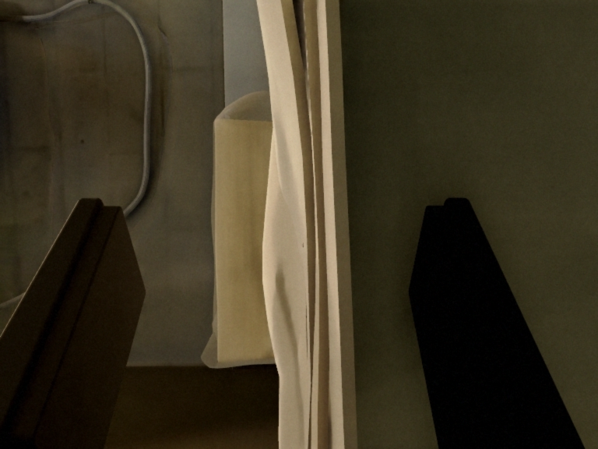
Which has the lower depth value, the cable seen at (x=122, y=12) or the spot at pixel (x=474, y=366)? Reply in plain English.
It looks like the spot at pixel (x=474, y=366) is nearer.
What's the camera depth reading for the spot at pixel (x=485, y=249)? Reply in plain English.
Roughly 81 millimetres.
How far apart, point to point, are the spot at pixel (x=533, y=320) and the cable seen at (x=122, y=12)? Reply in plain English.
roughly 674 millimetres
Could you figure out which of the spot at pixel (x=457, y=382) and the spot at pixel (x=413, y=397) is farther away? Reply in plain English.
The spot at pixel (x=413, y=397) is farther.
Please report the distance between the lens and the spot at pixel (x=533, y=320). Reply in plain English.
I'd estimate 128 millimetres.
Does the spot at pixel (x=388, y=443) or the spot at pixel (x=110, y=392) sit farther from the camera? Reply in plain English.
The spot at pixel (x=388, y=443) sits farther back.
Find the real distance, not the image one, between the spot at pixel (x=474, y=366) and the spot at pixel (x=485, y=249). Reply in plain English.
I'd say 20 millimetres.
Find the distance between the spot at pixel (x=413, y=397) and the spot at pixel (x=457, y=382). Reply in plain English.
About 61 millimetres, straight-line.
